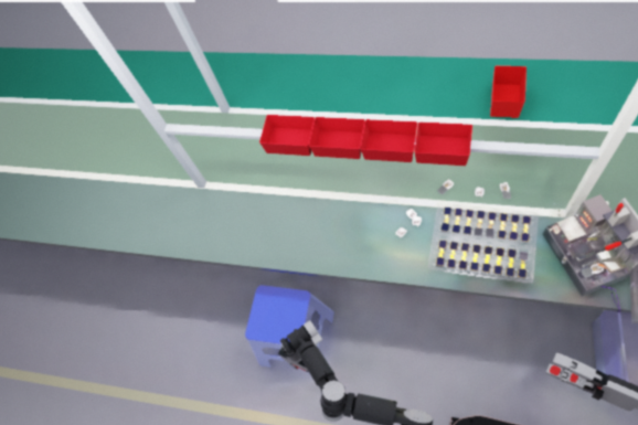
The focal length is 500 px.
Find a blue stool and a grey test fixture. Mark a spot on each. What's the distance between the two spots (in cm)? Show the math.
Blue stool: at (294, 312), depth ≈ 254.0 cm
Grey test fixture: at (577, 237), depth ≈ 209.2 cm
Gap across the image ≈ 127.8 cm
Depth gap = 254.0 - 209.2 = 44.8 cm
Distance = √(gap across the image² + depth gap²) = √(127.8² + 44.8²) = 135.4 cm
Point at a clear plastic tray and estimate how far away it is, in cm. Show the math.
Position in the image: (522, 257)
Opposite edges: (432, 237), (536, 248)
Size in pixels = √((536 - 432)² + (248 - 237)²) = 105 px
Physical size ≈ 44.8 cm
Depth = focal length × physical size / size in pixels = 500 × 44.8 / 105 = 213.3 cm
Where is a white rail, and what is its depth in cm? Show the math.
Position in the image: (311, 193)
Opposite edges: (205, 185), (557, 213)
Size in pixels = √((557 - 205)² + (213 - 185)²) = 353 px
Physical size ≈ 171.0 cm
Depth = focal length × physical size / size in pixels = 500 × 171.0 / 353 = 242.2 cm
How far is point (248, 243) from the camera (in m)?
2.41
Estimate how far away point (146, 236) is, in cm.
251.2
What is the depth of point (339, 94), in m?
2.69
